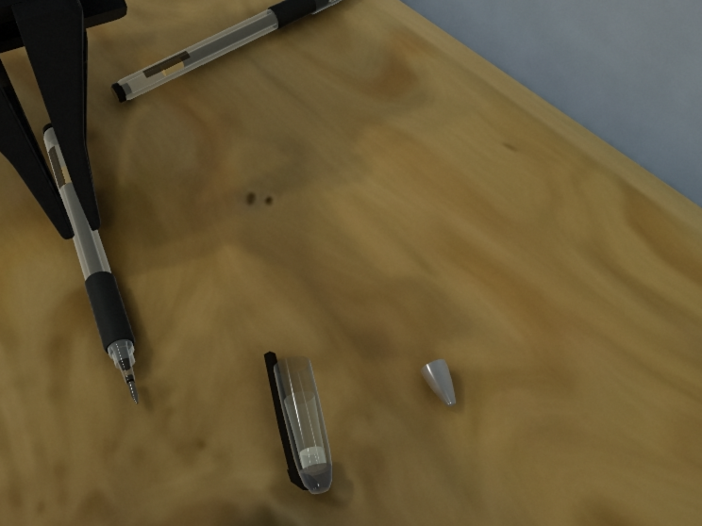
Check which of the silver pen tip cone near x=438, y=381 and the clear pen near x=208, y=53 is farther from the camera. the clear pen
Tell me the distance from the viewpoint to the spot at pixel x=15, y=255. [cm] 26.9 cm
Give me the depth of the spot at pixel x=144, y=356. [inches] 9.7 in
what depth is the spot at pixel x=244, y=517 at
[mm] 216 mm
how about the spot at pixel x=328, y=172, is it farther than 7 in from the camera yes
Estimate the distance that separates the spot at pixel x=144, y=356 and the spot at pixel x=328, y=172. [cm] 10.7 cm
